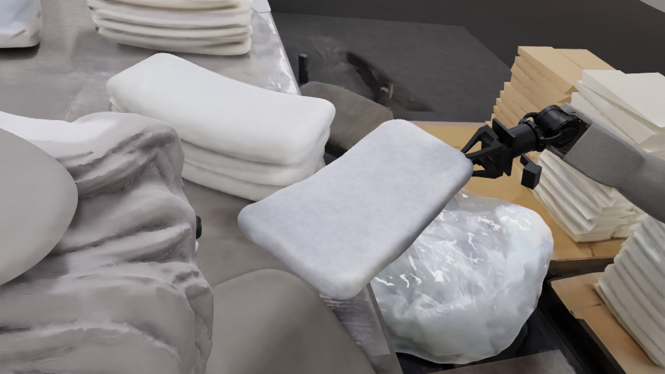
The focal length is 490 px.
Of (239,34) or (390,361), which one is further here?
(239,34)

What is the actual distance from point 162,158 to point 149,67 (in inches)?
21.18

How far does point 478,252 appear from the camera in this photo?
5.339 ft

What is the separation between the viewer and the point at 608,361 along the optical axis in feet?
5.420

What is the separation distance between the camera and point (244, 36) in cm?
155.1

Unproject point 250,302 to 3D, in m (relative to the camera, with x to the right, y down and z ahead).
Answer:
(-0.141, 0.198, 0.834)

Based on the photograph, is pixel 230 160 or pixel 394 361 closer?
pixel 394 361

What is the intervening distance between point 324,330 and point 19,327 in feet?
1.582

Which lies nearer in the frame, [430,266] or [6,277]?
[6,277]

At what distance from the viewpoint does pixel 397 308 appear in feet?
4.951

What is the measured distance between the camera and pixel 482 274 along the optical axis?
5.134 feet

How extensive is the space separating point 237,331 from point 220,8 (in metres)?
1.056

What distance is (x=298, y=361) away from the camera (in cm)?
76.3

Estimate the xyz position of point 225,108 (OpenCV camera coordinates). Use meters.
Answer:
(-0.226, -0.165, 1.028)

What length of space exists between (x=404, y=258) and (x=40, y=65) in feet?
4.042

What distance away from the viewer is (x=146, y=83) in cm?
102.6

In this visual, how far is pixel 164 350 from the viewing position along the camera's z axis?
484 millimetres
